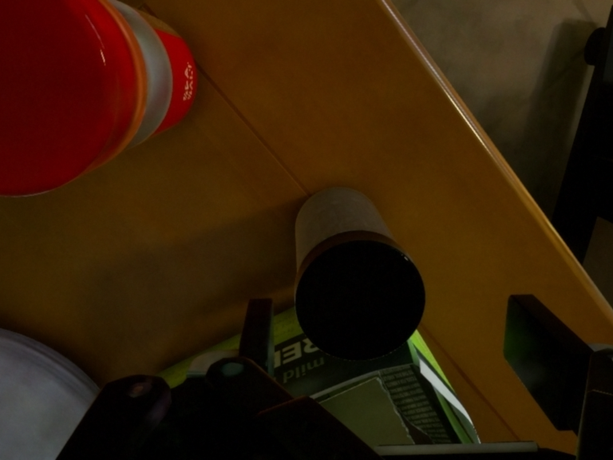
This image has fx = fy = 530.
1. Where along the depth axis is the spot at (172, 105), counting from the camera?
19 centimetres.
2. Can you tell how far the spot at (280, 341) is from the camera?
25 centimetres.
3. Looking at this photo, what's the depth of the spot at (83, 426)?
10 centimetres.
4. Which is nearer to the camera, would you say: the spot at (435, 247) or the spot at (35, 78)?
The spot at (35, 78).
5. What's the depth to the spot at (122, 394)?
11 centimetres.
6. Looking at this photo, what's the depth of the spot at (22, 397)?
24 centimetres.
